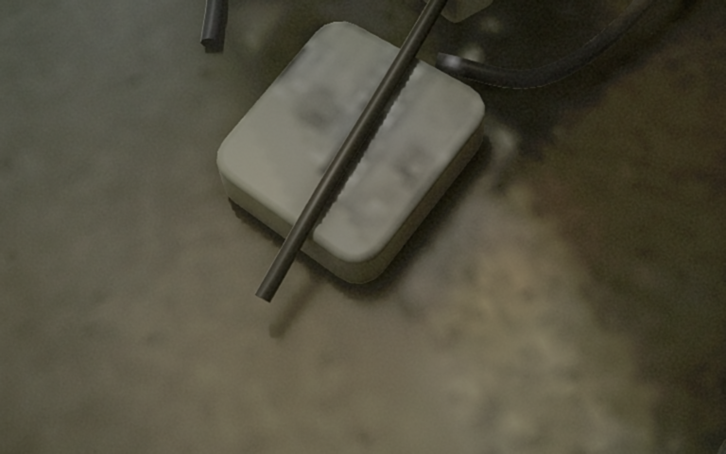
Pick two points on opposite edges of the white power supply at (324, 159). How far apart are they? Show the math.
Physical size: about 10.4 cm
Endpoints: (225, 188), (484, 113)
Size in pixels = sqrt((484 - 225)^2 + (188 - 113)^2) = 270 px
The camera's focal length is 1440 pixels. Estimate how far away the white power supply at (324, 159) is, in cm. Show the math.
Distance from the camera = focal length * physical size / size in pixels = 1440 * 10.4 / 270 = 55.5 cm
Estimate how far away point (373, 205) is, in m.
0.539
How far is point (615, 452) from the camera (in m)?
0.523
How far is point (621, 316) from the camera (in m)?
0.544
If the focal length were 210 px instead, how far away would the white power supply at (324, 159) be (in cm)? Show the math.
Distance from the camera = focal length * physical size / size in pixels = 210 * 10.4 / 270 = 8.1 cm
